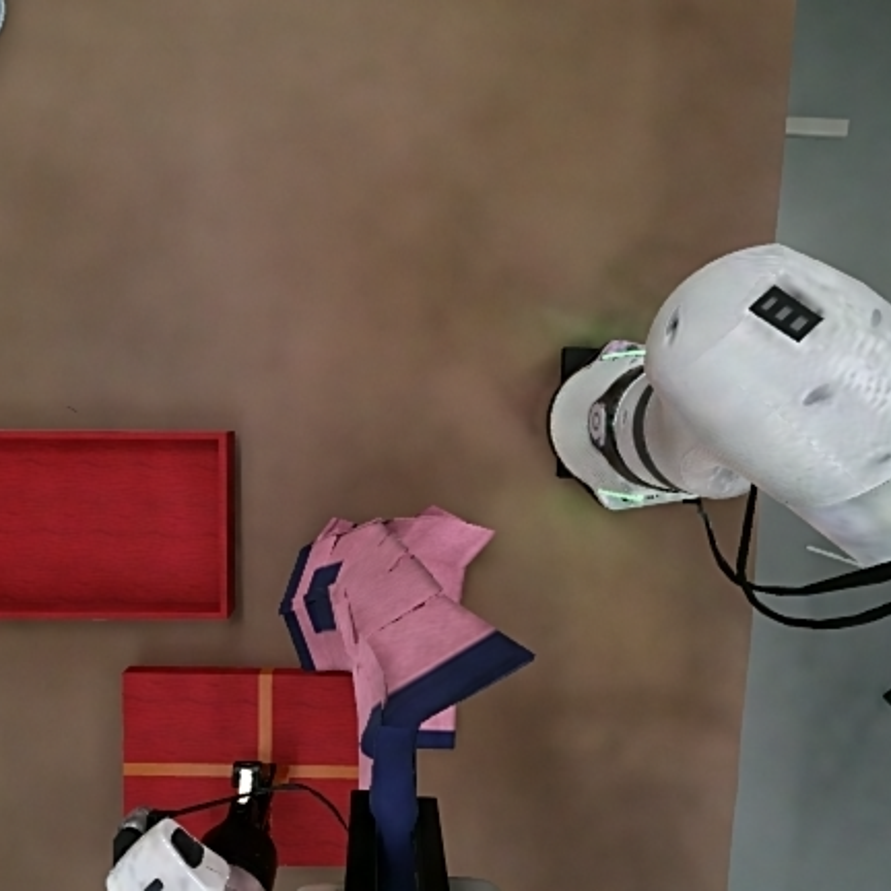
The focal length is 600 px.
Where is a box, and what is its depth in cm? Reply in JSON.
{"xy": [126, 541], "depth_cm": 69.5}
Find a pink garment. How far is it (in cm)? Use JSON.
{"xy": [386, 572], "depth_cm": 35.5}
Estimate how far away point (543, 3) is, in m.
0.674
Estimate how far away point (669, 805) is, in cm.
71.1
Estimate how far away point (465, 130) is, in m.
0.680
